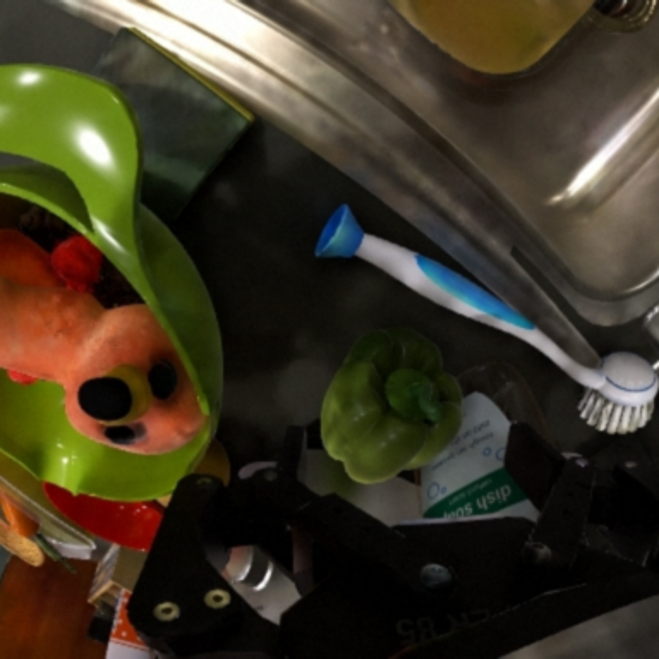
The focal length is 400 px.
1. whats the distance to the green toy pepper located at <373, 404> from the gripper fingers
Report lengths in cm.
Estimated at 2.4 centimeters.
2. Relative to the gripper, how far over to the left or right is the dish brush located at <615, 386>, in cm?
That's 15.5 centimeters right.
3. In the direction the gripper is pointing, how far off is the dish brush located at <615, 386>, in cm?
4.9 centimeters from the fingertips.
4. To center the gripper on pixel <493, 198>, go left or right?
Going by the photo, right.
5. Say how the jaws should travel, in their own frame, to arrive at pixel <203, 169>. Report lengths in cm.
Move 8.9 centimeters left, 11.8 centimeters up and 1.3 centimeters forward.
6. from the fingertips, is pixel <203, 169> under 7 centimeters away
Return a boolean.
False
